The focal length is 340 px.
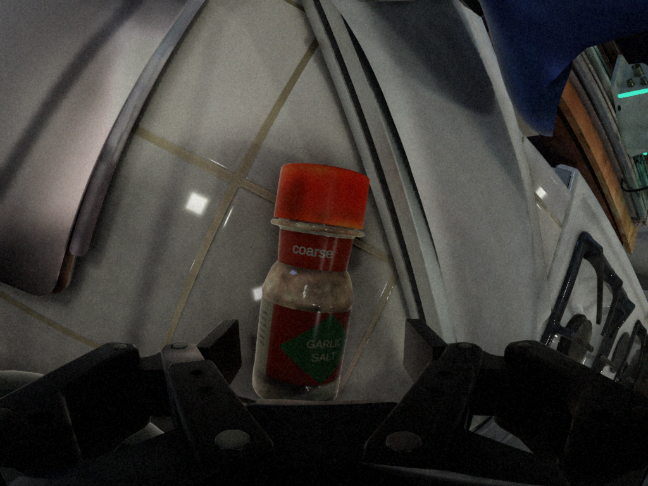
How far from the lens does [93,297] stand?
0.471ft

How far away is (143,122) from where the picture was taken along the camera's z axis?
145 millimetres

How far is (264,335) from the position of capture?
0.148m

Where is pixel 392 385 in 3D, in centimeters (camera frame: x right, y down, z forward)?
(4.8, 9.8, 21.5)

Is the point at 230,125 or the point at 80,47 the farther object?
the point at 230,125

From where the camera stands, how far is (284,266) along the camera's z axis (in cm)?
14.7

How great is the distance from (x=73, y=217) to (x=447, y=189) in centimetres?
17.7

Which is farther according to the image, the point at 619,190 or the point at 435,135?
the point at 619,190

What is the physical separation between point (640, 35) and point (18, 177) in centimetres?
85.1

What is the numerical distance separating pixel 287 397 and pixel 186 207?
0.340ft

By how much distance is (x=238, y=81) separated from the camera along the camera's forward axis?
15.9 cm

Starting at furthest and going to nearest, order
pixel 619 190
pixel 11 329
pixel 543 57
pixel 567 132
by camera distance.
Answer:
1. pixel 619 190
2. pixel 567 132
3. pixel 11 329
4. pixel 543 57

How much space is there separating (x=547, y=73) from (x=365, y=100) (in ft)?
0.279

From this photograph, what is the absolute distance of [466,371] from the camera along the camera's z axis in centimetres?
6.6

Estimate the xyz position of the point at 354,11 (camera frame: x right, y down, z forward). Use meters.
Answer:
(0.014, -0.107, 0.128)

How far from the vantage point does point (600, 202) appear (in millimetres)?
525

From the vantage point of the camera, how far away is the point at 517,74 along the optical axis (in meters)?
0.114

